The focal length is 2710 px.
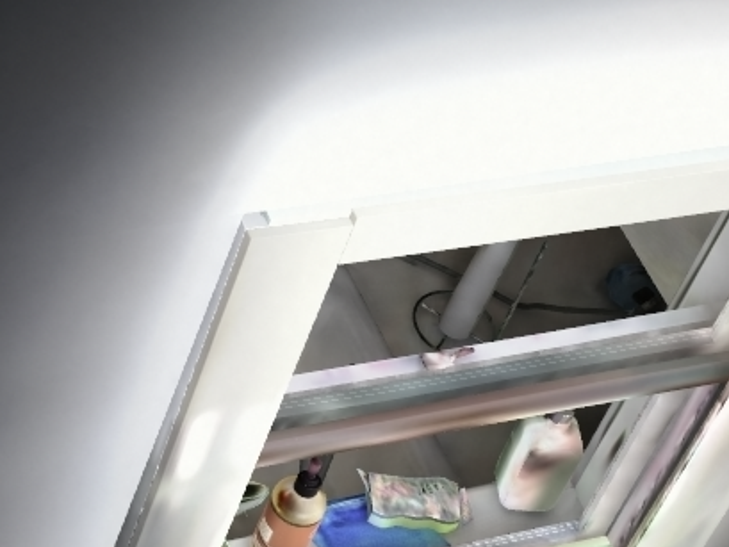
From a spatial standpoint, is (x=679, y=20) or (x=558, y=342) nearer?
(x=679, y=20)

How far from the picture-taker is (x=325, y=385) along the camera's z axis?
277.2 cm

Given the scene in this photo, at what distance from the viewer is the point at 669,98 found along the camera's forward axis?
2.495 m

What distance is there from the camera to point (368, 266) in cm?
392.5

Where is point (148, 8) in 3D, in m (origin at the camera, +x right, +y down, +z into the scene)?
(-0.166, -0.204, 2.086)

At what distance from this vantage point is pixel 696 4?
239.2cm

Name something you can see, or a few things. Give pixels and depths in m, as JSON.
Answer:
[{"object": "grey cylinder", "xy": [458, 309], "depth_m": 3.834}, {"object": "soap dispenser bottle", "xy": [528, 465], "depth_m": 3.276}, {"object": "window sash", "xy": [644, 446], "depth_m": 3.175}]

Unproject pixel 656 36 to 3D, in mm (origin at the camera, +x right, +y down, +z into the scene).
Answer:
(260, -211, 2406)

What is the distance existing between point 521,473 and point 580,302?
2.477ft

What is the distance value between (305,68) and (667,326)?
34.12 inches

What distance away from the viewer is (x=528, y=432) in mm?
3273

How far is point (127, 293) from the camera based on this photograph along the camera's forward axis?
93.53 inches

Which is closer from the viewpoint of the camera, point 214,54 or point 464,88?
point 214,54

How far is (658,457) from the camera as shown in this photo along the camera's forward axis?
10.426ft

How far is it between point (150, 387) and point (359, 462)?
132.1 centimetres

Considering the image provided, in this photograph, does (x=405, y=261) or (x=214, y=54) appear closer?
(x=214, y=54)

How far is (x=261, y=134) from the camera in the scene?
7.462 ft

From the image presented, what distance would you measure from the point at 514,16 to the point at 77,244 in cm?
41.6
